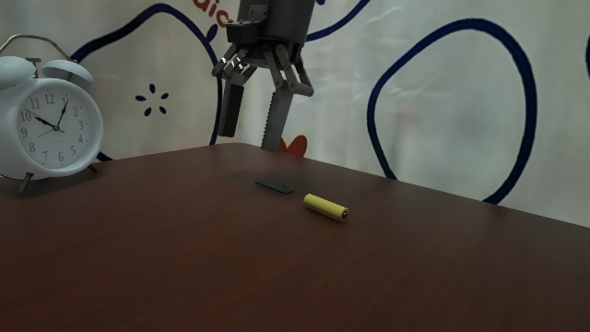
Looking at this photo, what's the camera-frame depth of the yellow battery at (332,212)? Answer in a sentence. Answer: It's 31.3 cm away.
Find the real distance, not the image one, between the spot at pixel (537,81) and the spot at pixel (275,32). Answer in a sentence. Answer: They're about 28.3 cm apart.
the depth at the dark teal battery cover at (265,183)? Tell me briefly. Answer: Roughly 40.5 cm from the viewpoint.
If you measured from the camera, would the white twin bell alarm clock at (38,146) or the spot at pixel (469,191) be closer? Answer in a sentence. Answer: That's the white twin bell alarm clock at (38,146).
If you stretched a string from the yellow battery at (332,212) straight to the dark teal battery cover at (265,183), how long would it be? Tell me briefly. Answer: ~11.9 cm
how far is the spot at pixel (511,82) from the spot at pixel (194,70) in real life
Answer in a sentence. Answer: I'd say 44.8 cm.
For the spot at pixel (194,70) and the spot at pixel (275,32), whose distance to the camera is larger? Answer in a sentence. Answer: The spot at pixel (194,70) is deeper.
